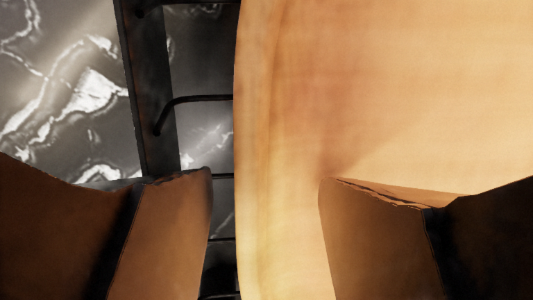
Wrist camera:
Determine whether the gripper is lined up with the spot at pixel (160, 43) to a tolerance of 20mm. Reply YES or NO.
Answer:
NO
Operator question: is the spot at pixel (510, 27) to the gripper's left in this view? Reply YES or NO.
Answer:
NO
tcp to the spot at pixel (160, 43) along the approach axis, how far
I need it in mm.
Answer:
roughly 25mm
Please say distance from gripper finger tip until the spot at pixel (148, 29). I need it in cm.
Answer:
roughly 4.8cm
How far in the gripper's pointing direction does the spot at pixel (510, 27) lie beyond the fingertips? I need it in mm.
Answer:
roughly 19mm
